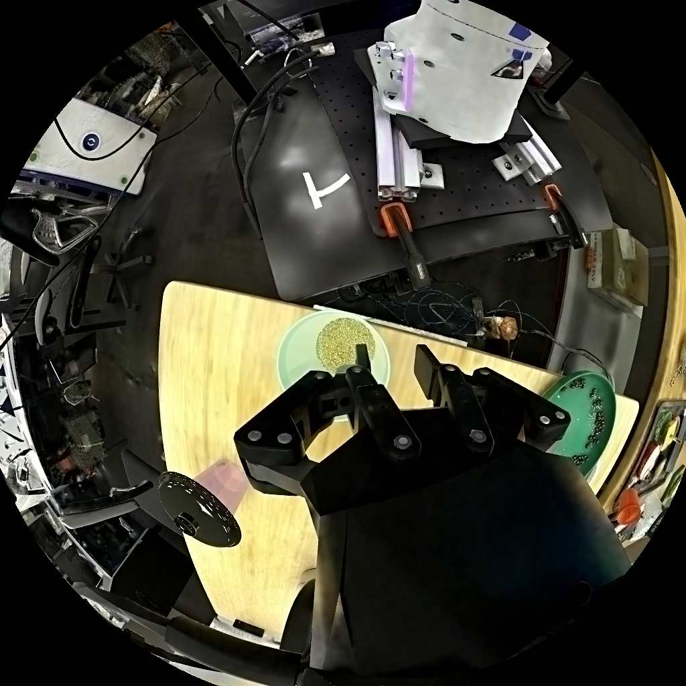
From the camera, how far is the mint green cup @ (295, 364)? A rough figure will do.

The camera sees the mint green cup @ (295, 364) at a depth of 19 cm.

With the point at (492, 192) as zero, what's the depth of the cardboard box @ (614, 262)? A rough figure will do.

With the point at (492, 192) set to zero depth, the cardboard box @ (614, 262) sits at 34 cm.

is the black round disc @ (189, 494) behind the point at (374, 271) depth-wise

no

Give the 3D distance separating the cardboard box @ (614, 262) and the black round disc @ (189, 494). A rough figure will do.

The cardboard box @ (614, 262) and the black round disc @ (189, 494) are 148 cm apart.

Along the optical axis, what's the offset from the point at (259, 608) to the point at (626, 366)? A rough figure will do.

The point at (626, 366) is more remote from the camera than the point at (259, 608) by 38 cm.

